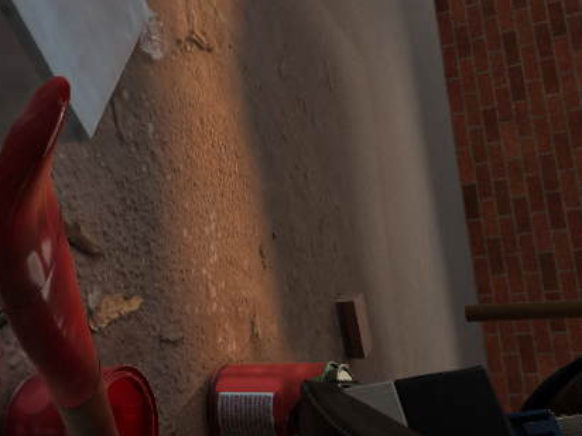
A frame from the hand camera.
(1) depth of the brown block at (x=353, y=311)
No need to be exact.
Solution: 43 inches
(2) Given 10 inches, is pixel (x=109, y=435) nearer the camera than that? (Y/N)
Solution: Y
(3) Determine the additional camera distance of pixel (x=400, y=295) over the paint brush at (x=38, y=241). No need to be exact.
Solution: 63 inches
(4) What distance is pixel (x=95, y=376) from the camera at? No need to be exact.
Solution: 5 inches
(5) How far does pixel (x=359, y=24) lie from the point of view of this shot? No need to be exact.
Solution: 66 inches
(6) Based on this photo, what's the distance between the paint brush at (x=38, y=241) and the brown block at (x=353, y=311)? No need to be exact.
Solution: 40 inches
(7) Find which of pixel (x=48, y=141) and pixel (x=403, y=223) lies farther from the camera.
Solution: pixel (x=403, y=223)
(8) Now find how far pixel (x=403, y=223) is from pixel (x=359, y=24). No need to be exact.
Solution: 23 inches
